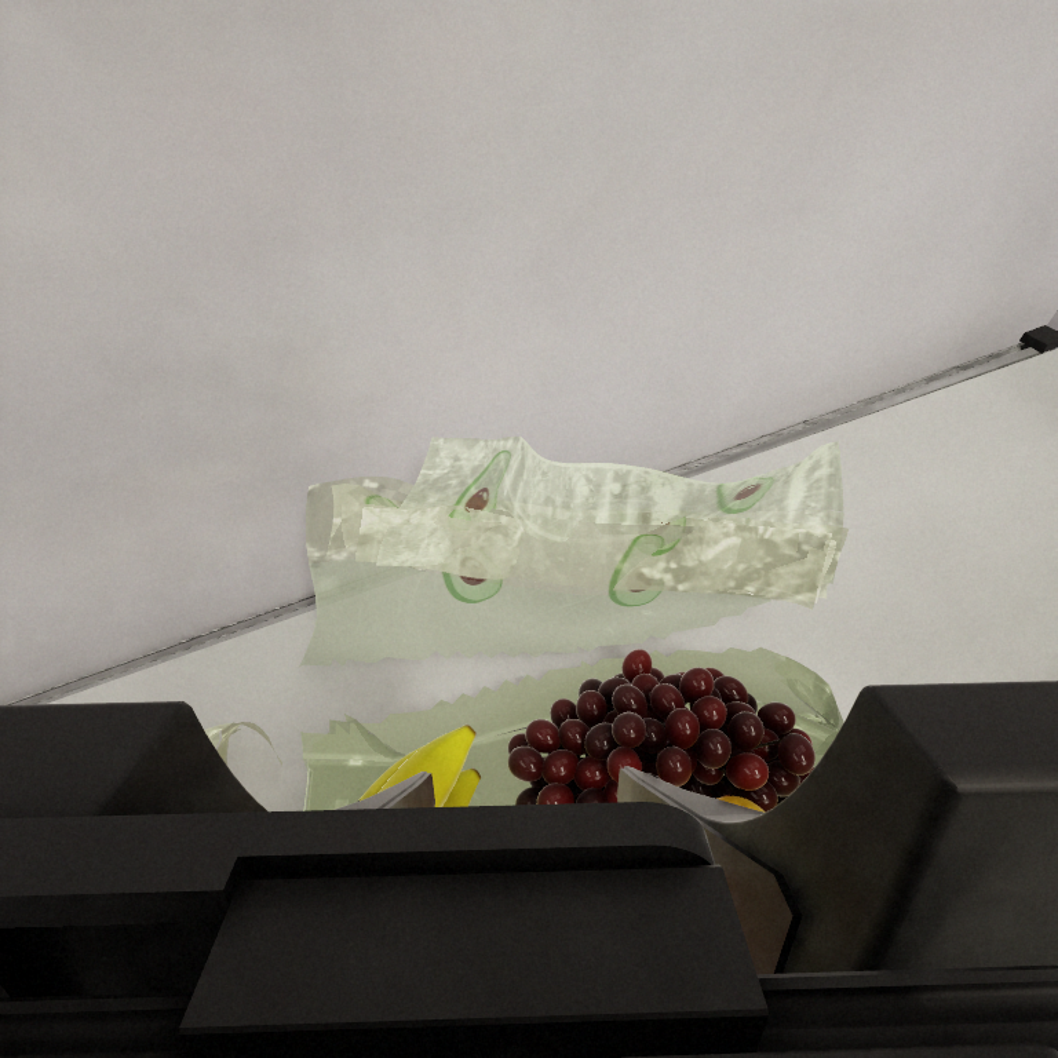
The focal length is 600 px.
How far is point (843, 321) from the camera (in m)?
0.520
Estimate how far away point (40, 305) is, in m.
0.268
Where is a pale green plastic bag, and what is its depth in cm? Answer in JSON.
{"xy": [678, 568], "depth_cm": 38.8}
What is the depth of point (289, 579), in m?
0.453
